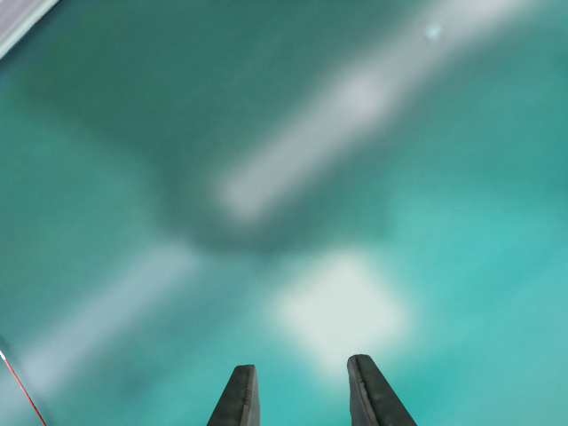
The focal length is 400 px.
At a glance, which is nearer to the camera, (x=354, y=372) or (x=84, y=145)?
(x=354, y=372)

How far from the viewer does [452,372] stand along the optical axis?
19.5 centimetres

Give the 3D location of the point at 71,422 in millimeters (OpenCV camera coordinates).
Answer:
(-110, 108, 209)

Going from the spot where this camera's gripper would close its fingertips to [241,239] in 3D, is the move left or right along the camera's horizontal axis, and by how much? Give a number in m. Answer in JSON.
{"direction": "left", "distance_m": 0.024}

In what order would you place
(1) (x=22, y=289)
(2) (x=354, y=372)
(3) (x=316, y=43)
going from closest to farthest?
(2) (x=354, y=372)
(3) (x=316, y=43)
(1) (x=22, y=289)

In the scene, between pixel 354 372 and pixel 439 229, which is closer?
pixel 354 372

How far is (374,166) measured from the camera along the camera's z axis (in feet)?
0.59

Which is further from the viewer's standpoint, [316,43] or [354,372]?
[316,43]

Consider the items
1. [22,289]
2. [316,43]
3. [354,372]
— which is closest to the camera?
[354,372]

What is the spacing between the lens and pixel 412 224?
0.604 feet

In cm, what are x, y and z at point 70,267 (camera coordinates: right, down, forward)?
(-10.3, 2.6, 19.5)

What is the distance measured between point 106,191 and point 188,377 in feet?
0.33

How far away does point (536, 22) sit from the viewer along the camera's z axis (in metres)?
0.17

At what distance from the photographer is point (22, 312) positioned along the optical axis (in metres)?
0.20

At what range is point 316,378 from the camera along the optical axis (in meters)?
0.20

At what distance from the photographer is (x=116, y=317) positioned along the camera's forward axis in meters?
0.20

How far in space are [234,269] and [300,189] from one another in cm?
4.9

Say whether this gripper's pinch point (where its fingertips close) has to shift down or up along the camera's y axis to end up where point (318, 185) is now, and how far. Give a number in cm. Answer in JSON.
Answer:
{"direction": "up", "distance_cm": 5.3}

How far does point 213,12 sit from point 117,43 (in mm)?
44

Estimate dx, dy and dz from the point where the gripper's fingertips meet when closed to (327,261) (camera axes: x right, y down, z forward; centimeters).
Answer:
(1.5, -1.8, 8.8)

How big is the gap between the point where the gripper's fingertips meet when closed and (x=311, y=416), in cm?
11.9

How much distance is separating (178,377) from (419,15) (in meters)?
0.20

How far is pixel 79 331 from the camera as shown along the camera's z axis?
0.20m

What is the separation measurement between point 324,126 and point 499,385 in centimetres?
15.0

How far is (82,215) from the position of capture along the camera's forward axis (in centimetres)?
19.0

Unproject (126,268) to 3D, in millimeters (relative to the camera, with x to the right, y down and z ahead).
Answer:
(-75, 27, 194)

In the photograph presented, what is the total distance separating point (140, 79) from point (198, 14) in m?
0.04
